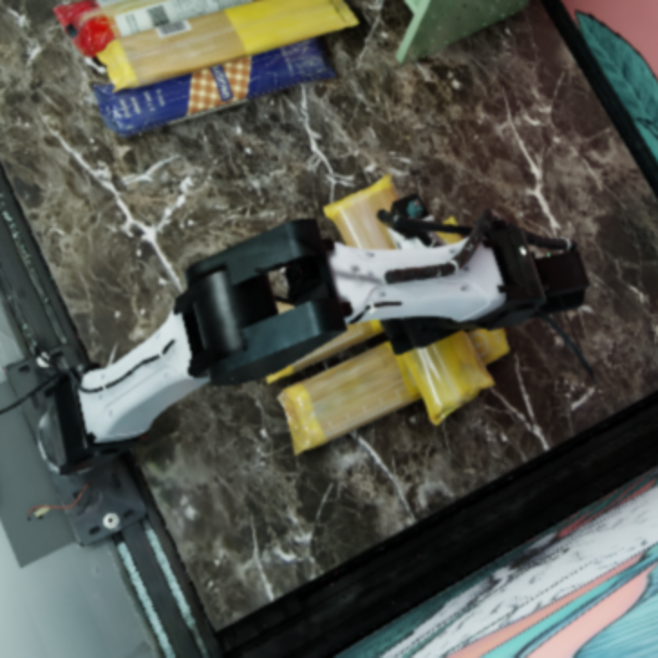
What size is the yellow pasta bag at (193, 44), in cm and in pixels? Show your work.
Physical size ≈ 29.3 cm
Endpoints: (107, 68), (345, 2)
Size in pixels = sqrt((345 - 107)^2 + (68 - 2)^2) = 247 px
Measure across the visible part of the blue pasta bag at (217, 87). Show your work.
Physical size ≈ 26.7 cm
Endpoints: (101, 113), (328, 63)
Size in pixels = sqrt((328 - 101)^2 + (113 - 63)^2) = 232 px
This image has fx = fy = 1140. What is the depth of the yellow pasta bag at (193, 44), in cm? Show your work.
Distance = focal length * physical size / size in pixels = 1140 * 29.3 / 247 = 135.2 cm
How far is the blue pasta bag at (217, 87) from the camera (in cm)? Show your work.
Distance = focal length * physical size / size in pixels = 1140 * 26.7 / 232 = 131.2 cm
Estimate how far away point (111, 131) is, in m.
1.294
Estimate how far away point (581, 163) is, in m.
1.429
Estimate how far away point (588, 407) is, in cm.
131.6
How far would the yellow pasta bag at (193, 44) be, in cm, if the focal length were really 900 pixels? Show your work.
Distance = focal length * physical size / size in pixels = 900 * 29.3 / 247 = 106.8 cm
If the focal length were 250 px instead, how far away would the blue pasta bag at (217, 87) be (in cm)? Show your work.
Distance = focal length * physical size / size in pixels = 250 * 26.7 / 232 = 28.8 cm
